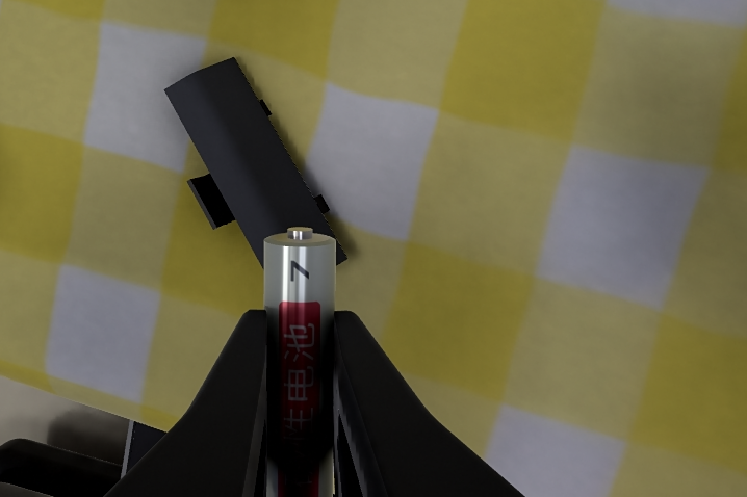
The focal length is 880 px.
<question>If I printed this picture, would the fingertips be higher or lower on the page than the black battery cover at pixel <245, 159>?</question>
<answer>lower</answer>
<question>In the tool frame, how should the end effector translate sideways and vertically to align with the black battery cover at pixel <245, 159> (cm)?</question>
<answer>1.0 cm left, 1.3 cm down</answer>
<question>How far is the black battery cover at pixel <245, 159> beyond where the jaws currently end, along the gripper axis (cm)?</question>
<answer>7.3 cm</answer>
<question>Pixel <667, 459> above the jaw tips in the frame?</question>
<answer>no</answer>
